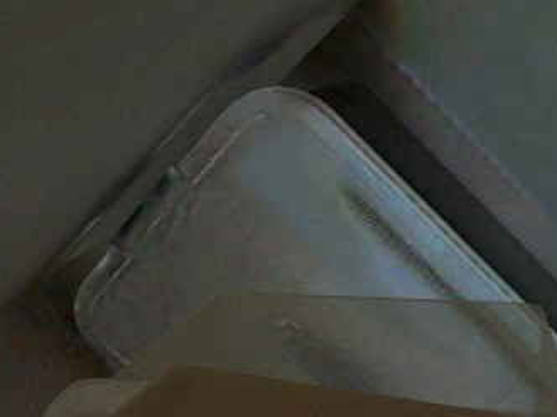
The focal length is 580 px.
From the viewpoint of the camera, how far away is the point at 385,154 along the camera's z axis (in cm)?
49.7

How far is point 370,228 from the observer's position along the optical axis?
43.8 centimetres

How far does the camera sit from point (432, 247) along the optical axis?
423 millimetres

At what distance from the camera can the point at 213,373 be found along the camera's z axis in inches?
9.48

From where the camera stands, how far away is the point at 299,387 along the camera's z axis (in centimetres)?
22.9

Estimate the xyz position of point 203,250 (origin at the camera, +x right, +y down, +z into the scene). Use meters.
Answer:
(-0.059, 0.036, 0.498)

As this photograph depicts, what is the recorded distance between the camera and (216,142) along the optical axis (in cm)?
45.4

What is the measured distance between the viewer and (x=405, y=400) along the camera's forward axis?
0.218m

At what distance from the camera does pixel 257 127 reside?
0.443m

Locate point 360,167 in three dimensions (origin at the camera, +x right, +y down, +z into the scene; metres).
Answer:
(0.062, -0.029, 0.421)

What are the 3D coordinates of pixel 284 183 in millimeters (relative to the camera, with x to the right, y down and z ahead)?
(8, -19, 450)

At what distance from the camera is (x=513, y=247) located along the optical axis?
1.976ft
